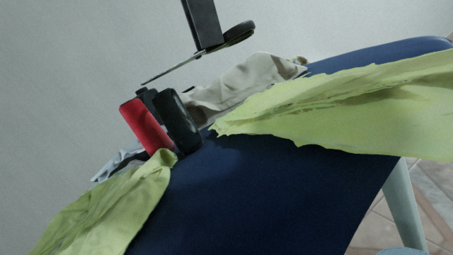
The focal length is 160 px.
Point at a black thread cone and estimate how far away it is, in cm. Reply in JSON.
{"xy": [173, 118], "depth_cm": 28.4}
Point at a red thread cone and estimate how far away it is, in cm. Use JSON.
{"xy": [140, 120], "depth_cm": 32.7}
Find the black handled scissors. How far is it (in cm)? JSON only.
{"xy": [242, 30], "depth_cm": 20.1}
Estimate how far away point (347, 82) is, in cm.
20.0
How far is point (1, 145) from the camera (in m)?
0.627
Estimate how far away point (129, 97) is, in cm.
75.5
